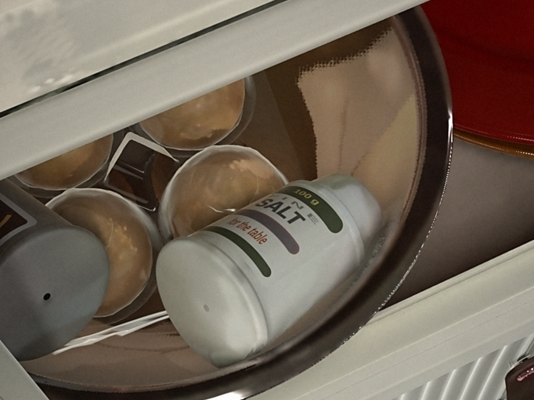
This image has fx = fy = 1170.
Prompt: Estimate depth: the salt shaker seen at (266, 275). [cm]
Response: around 33.4 centimetres

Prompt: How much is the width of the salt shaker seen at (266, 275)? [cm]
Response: around 3.8 centimetres

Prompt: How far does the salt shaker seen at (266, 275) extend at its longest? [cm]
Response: around 7.5 centimetres

